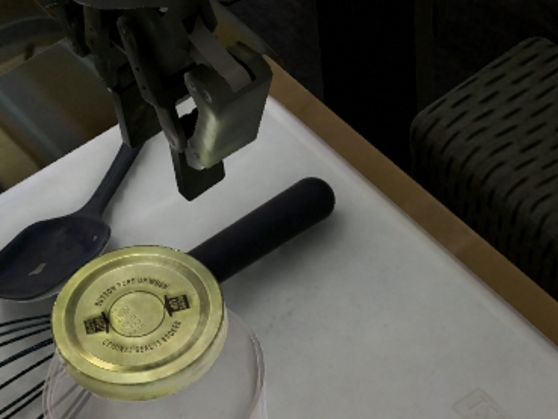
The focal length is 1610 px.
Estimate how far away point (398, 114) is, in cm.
135.4
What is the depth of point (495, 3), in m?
1.903
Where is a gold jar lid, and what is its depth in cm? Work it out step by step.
Position in the image: (156, 307)
Endpoints: (54, 344), (223, 302)
Size in the image = √((223 − 54)² + (344 − 302)²) = 174 px
Actual size ≈ 6.4 cm
Distance from the camera = focal length × actual size ÷ size in the image = 1610 × 6.4 ÷ 174 = 59.2 cm
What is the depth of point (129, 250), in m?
0.618
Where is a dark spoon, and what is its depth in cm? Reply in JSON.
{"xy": [58, 239], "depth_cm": 85.2}
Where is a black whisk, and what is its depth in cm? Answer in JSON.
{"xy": [40, 345], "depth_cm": 74.8}
